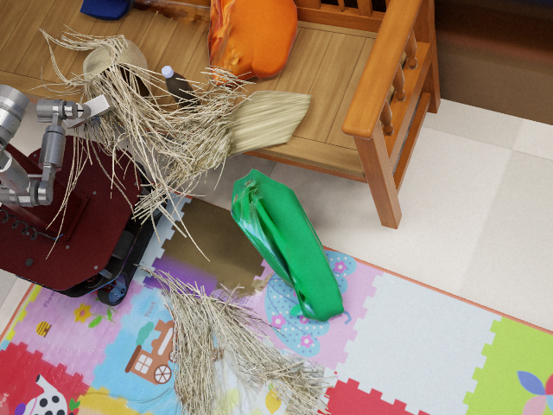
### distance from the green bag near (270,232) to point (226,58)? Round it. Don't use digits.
fifty-seven centimetres

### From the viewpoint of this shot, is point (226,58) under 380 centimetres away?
yes

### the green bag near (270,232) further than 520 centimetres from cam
no

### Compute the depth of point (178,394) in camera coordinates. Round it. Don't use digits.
two hundred twenty-three centimetres

